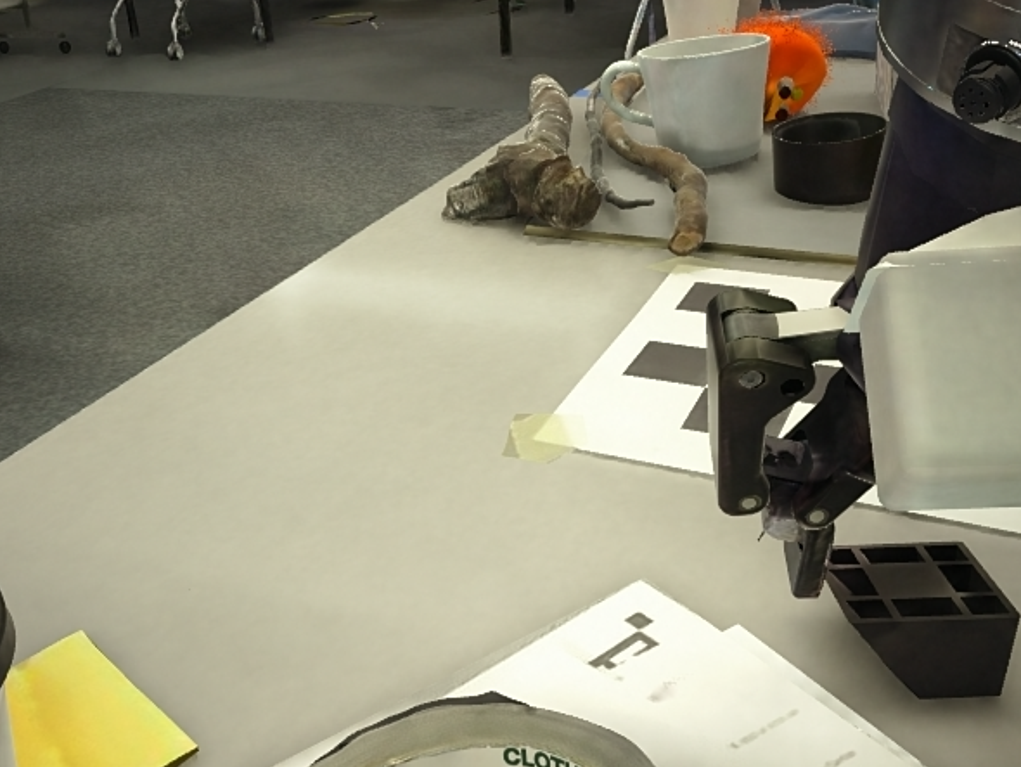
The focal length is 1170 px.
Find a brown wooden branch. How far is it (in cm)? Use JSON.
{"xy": [523, 180], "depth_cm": 73.5}
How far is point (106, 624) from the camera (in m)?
0.420
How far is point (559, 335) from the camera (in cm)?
60.8
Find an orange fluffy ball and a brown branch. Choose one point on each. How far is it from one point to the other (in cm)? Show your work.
Orange fluffy ball: pixel (795, 52), depth ≈ 86.2 cm
Brown branch: pixel (694, 210), depth ≈ 68.7 cm
Difference across the image ≈ 18.2 cm
Depth difference = 86.2 − 68.7 = 17.5 cm
Straight-line distance = √(difference across the image² + depth difference²) = √(18.2² + 17.5²) = 25.2 cm
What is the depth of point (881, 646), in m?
0.353
